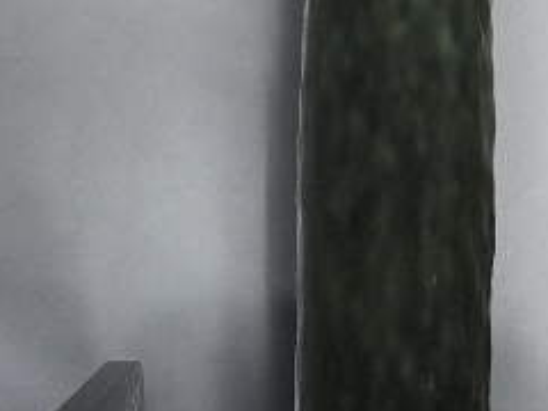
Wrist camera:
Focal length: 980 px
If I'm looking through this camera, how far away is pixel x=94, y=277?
About 198 mm.
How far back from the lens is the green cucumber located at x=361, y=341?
About 162 mm.
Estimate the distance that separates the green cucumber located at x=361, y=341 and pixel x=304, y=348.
About 14 mm.
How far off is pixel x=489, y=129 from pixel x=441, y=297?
About 38 mm.
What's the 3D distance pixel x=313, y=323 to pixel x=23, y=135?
About 76 mm.
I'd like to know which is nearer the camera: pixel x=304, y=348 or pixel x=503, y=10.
Pixel x=304, y=348.
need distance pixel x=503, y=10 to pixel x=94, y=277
About 116 mm.
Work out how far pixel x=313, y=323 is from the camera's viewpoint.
About 171 mm.
